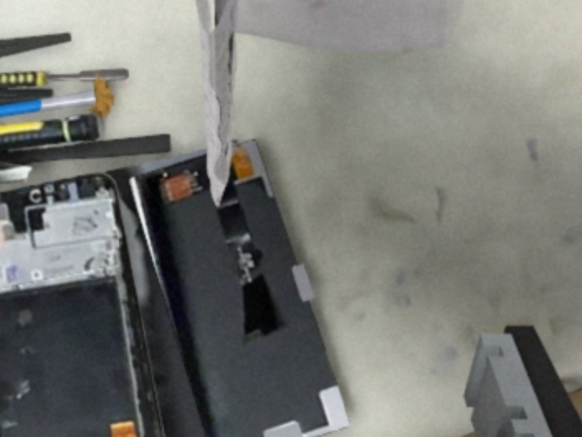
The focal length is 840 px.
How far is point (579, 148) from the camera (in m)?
0.421
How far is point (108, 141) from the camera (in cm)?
42.7
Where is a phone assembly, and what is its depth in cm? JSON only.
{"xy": [66, 270], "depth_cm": 38.0}
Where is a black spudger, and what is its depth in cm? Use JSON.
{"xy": [113, 151], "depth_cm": 42.6}
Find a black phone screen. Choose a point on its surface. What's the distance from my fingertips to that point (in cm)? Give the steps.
Where the fingertips would meet: pixel (184, 361), depth: about 11.3 cm
Black phone screen: pixel (240, 245), depth: about 40.2 cm
Ahead = object depth - fingertip depth = 40.2 - 11.3 = 28.9 cm
Right of the fingertips: about 1.8 cm
Down from the fingertips: about -0.7 cm
Total distance = sqrt(ahead^2 + right^2 + down^2) = sqrt(28.9^2 + 1.8^2 + (-0.7)^2) = 29.0 cm
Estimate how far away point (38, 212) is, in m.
0.384
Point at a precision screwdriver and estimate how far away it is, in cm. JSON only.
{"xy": [90, 128], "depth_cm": 41.8}
